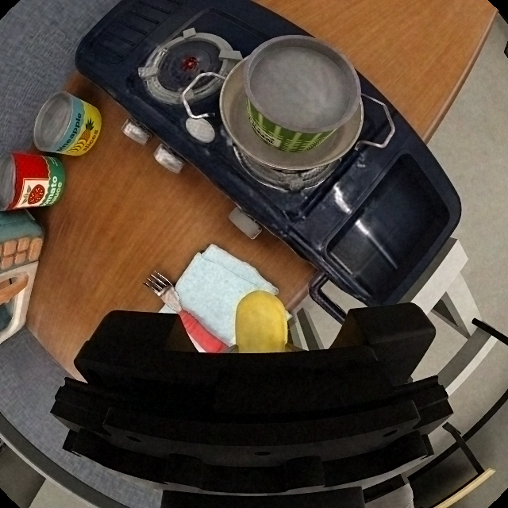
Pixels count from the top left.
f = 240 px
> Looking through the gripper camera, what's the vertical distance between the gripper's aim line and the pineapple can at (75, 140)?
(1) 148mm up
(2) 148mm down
1
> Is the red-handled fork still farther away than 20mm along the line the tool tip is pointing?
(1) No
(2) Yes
2
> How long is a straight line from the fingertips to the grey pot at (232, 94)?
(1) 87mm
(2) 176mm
2
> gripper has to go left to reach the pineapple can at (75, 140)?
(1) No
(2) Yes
2
